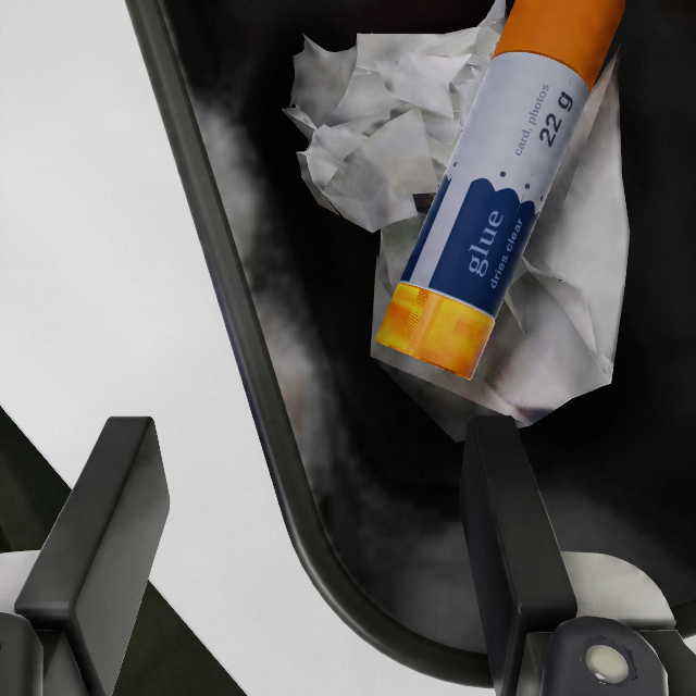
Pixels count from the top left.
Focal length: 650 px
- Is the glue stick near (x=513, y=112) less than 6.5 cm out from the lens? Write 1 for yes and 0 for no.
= 0
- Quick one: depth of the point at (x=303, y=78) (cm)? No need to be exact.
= 20
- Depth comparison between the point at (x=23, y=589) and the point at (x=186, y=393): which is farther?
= point at (x=186, y=393)
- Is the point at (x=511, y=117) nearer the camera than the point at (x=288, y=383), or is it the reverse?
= point at (x=288, y=383)
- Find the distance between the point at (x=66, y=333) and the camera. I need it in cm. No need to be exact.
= 28
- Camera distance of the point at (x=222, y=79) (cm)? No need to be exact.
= 19
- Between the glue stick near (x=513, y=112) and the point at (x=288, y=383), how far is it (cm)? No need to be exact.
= 9
